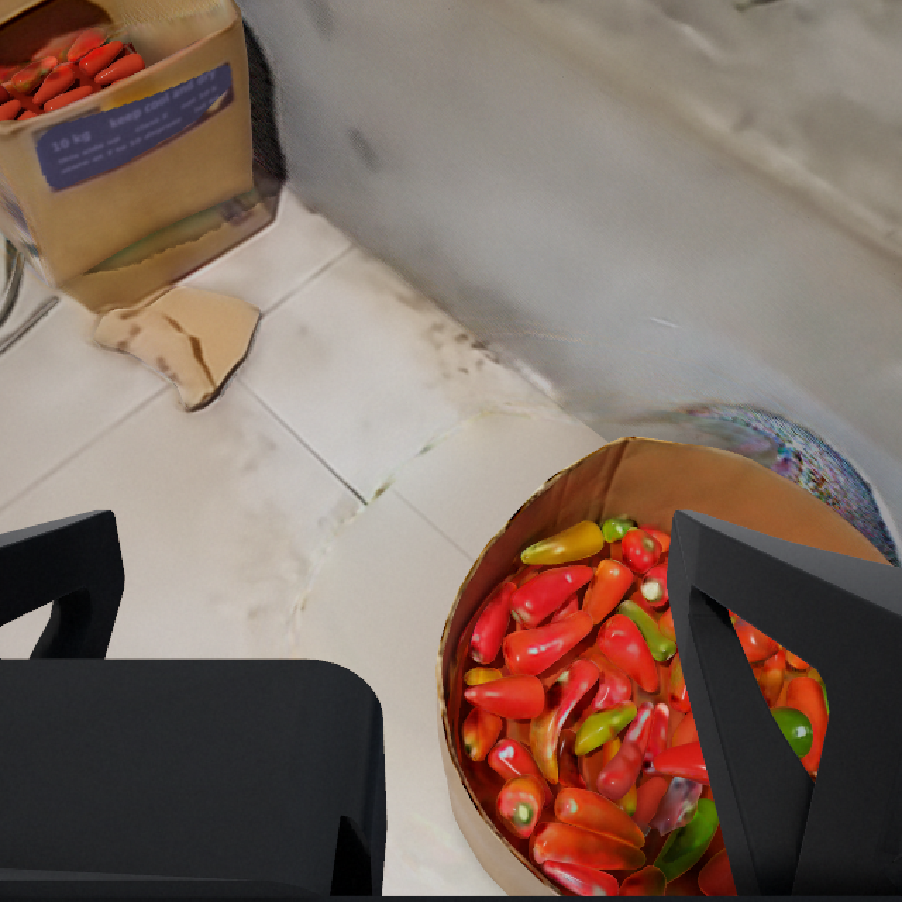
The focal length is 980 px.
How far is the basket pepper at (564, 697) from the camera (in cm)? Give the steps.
True size ≈ 9.3 cm
Endpoints: (538, 765), (579, 659)
Size in pixels = √((579 - 538)² + (765 - 659)²) = 114 px
Depth = focal length · true size / size in pixels = 980 · 9.3 / 114 = 79.9 cm
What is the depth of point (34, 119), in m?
0.95
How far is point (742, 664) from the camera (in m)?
0.14
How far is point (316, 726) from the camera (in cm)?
7.2
